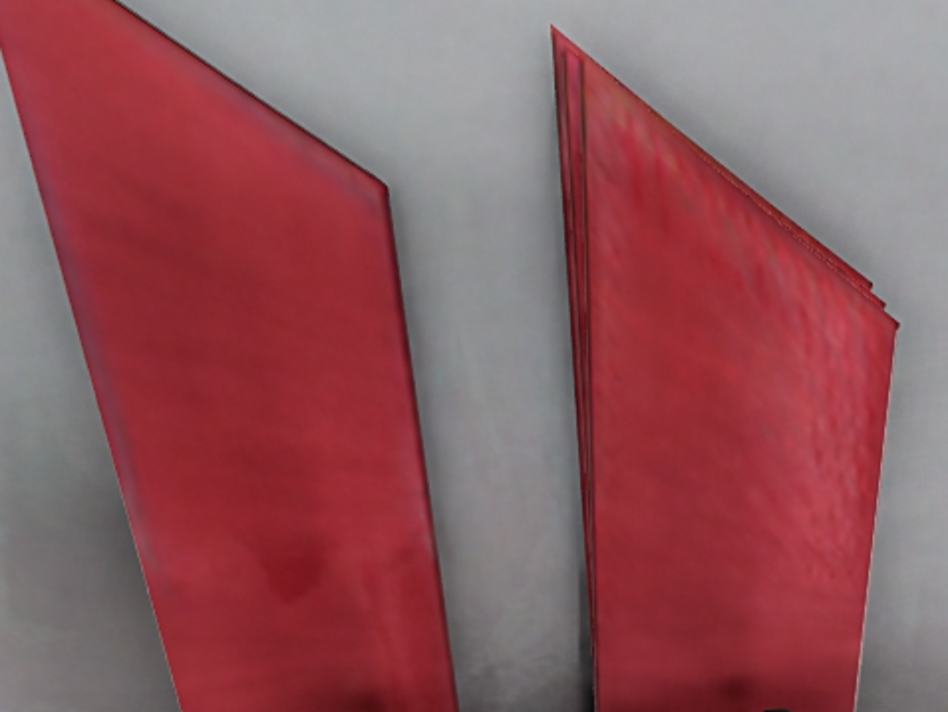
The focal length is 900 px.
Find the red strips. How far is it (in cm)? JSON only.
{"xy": [710, 368], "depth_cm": 9.5}
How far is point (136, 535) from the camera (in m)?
0.100
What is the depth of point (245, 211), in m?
0.090
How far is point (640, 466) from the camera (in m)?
0.099
